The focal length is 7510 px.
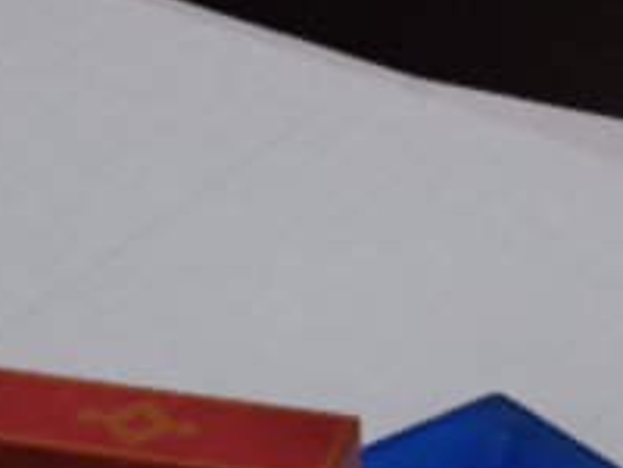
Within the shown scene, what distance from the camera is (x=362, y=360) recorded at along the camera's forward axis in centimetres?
68.7

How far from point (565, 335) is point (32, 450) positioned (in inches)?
5.52

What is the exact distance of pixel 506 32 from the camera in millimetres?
1903

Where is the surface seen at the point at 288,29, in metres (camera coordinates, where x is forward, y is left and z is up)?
(1.941, 0.006, 0.053)

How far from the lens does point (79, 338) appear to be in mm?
691

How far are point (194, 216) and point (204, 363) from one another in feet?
0.089

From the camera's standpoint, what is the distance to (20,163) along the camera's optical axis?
0.719 m

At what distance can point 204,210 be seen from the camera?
0.711 meters

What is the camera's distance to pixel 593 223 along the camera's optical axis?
70.9cm

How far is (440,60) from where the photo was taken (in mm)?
1916

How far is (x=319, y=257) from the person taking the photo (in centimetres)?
70.4

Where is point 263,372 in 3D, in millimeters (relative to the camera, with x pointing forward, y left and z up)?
(685, 4, -13)

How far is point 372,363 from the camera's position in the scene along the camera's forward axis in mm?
687

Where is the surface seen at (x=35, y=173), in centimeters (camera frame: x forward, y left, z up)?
(71.8, 2.6, 0.6)
